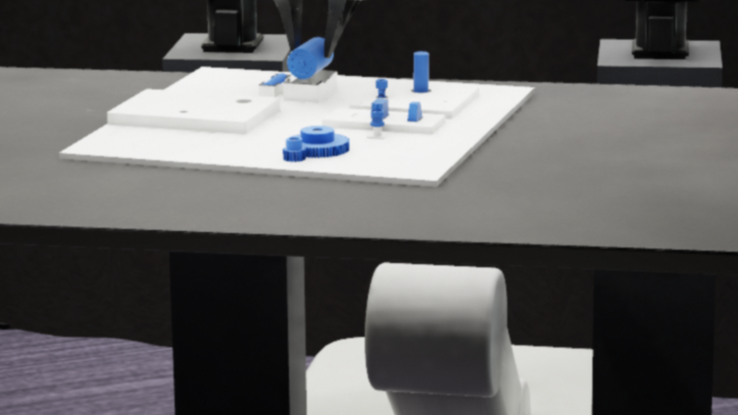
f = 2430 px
The spot at pixel [206, 226] has a depth from the camera of 2.16 metres.
The large blue round gear near [314, 139] has a depth from the camera of 2.36 metres.
The white task board near [239, 132] has a depth from the camera of 2.44 metres.
The blue peg near [419, 81] has a depth from the camera of 2.56 metres.
The thick blue cylinder near [307, 63] has a depth from the camera of 2.56 metres.
The spot at pixel [277, 297] has a depth from the camera of 2.87 metres.
From the lens, the spot at pixel [536, 413] is about 3.14 metres away.
Looking through the camera, the spot at pixel [693, 126] is about 2.48 metres away.
